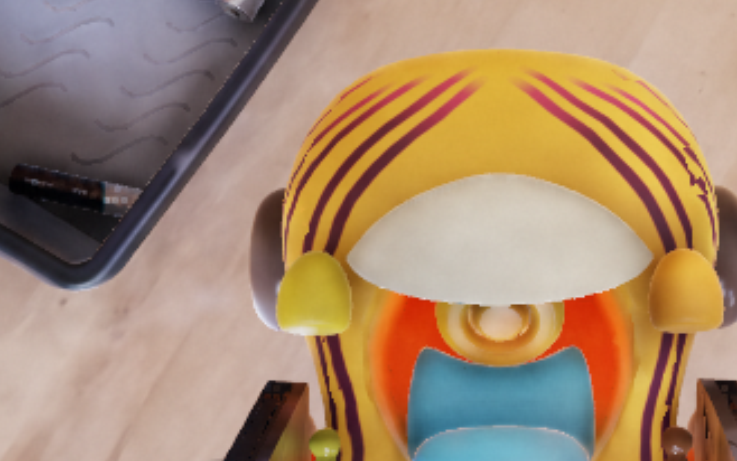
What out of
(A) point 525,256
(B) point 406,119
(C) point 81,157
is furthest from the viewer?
(C) point 81,157

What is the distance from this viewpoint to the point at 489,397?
188 mm

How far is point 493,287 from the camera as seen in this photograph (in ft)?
0.550

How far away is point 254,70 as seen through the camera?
0.336 meters

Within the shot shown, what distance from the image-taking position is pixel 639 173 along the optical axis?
18.1 cm

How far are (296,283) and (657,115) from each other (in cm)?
6.9

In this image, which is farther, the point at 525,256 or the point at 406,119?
the point at 406,119

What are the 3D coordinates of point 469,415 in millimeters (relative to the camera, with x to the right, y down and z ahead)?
(17, 31, 187)

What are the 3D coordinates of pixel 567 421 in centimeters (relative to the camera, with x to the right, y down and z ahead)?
(3.4, 3.2, 18.5)

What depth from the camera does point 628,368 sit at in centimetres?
18.2

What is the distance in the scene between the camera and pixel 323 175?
190 millimetres

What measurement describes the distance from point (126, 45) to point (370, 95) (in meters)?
0.215

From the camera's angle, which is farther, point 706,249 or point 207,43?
point 207,43

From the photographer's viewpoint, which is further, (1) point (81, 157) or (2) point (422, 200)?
(1) point (81, 157)

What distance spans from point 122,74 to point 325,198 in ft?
0.725

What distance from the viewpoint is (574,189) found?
179 mm

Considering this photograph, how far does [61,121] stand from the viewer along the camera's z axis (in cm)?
38.7

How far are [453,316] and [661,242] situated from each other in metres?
0.036

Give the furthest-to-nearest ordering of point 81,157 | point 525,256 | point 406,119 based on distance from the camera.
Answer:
point 81,157, point 406,119, point 525,256

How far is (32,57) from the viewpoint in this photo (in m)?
0.392

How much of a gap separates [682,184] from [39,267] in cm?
20.7

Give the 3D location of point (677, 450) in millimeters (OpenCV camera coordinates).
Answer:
(51, 36, 179)

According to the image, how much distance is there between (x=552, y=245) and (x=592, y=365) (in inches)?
1.34
